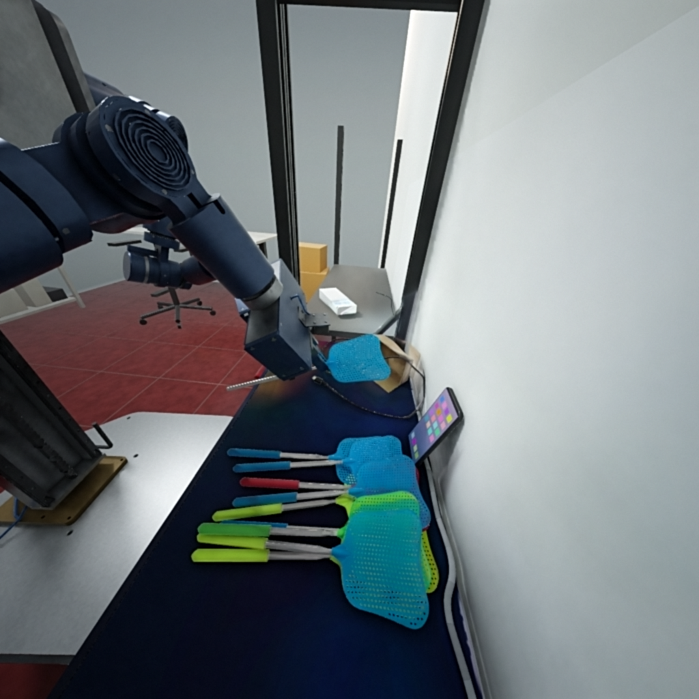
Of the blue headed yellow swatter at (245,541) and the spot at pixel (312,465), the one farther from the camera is the spot at pixel (312,465).
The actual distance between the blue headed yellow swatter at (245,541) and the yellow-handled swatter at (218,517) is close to 0.058 meters.
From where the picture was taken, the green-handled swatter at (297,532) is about 0.303 meters away.
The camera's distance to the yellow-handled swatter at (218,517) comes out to 0.322 meters.
